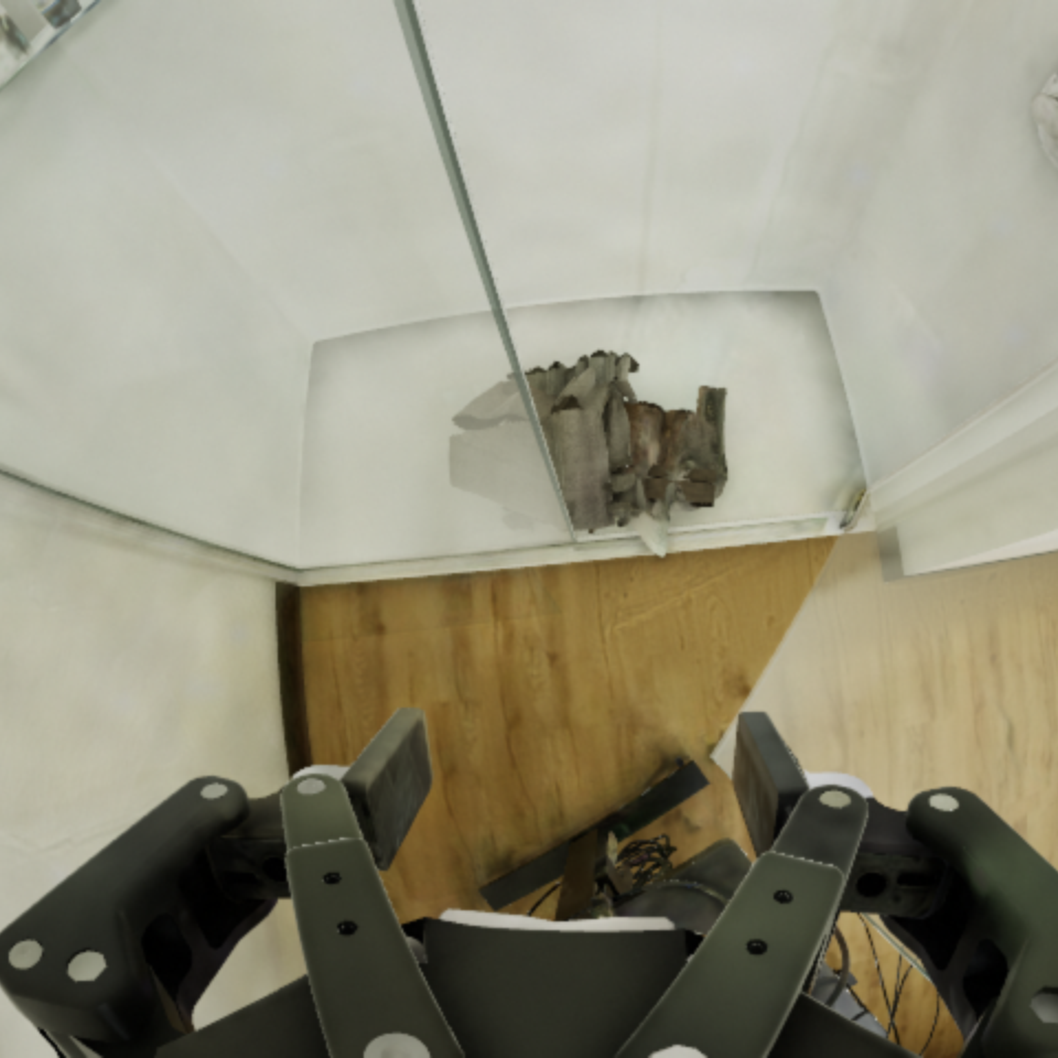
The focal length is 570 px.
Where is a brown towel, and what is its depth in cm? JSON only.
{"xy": [686, 448], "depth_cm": 132.1}
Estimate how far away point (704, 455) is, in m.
1.343
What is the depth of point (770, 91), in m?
0.837
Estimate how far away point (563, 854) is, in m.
1.165
